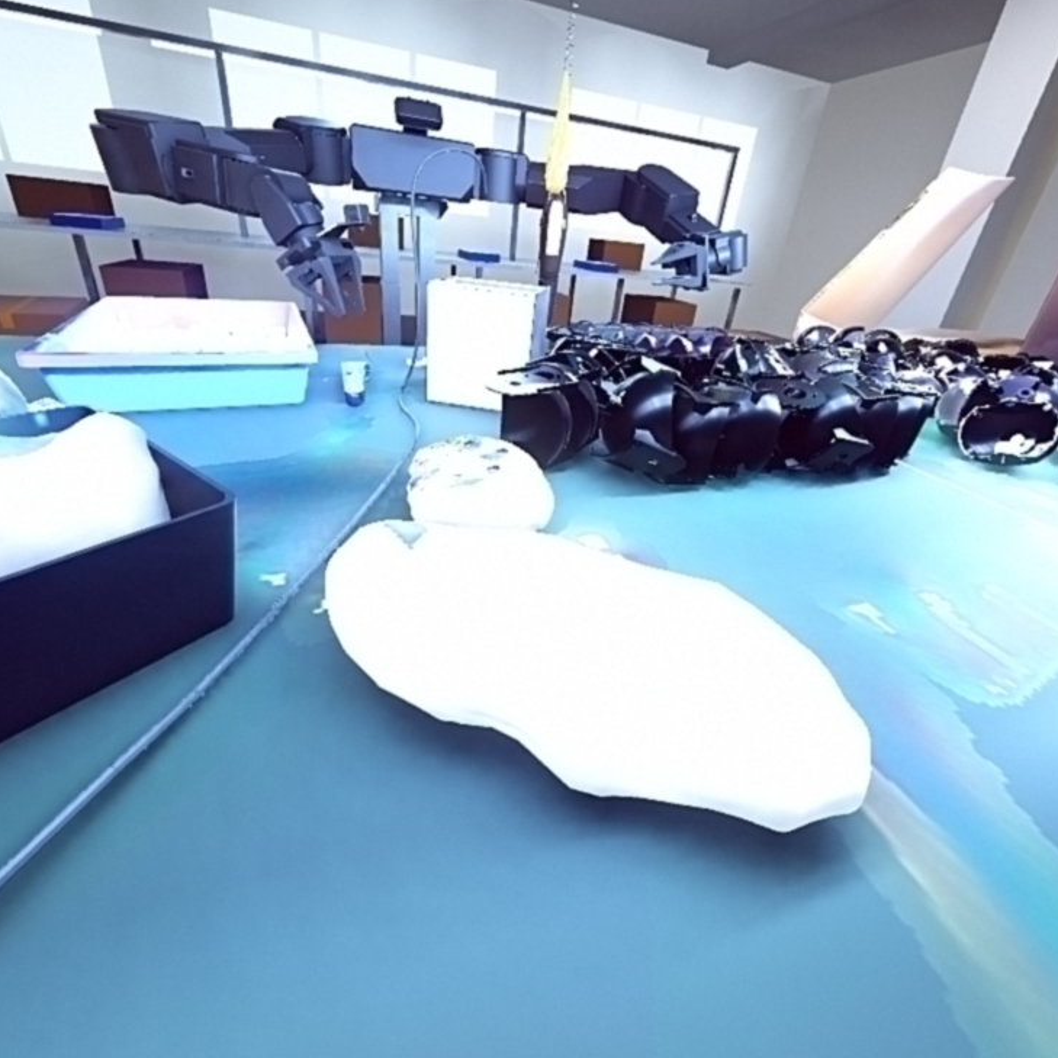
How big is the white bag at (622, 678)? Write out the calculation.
Physical size ~ 22.9 cm
Edges: (325, 592), (870, 751)
Size in the image = sqrt((870 - 325)**2 + (751 - 592)**2) = 568 px
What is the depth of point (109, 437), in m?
0.252
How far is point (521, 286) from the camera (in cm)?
63.7
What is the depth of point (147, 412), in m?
0.509
